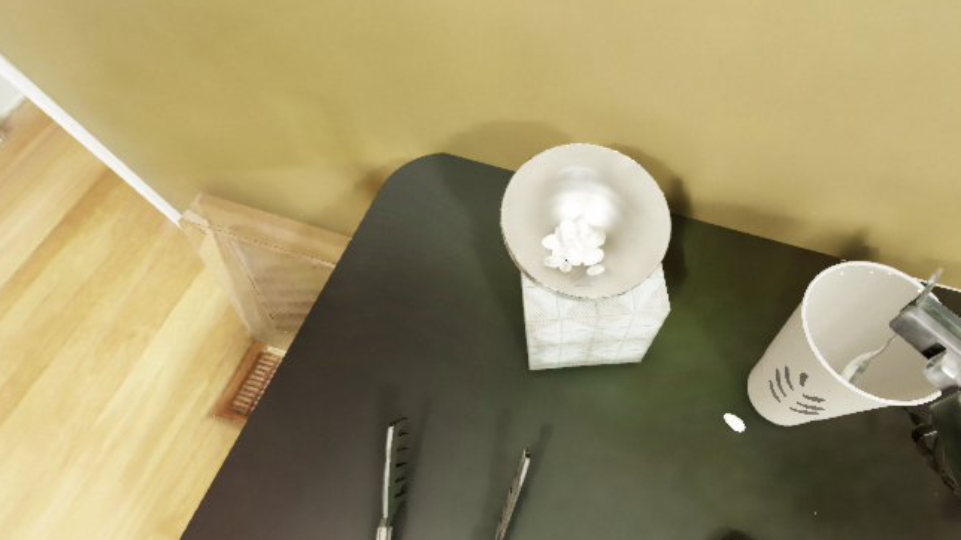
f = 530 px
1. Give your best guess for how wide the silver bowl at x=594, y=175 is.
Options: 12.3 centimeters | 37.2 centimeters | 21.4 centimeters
12.3 centimeters
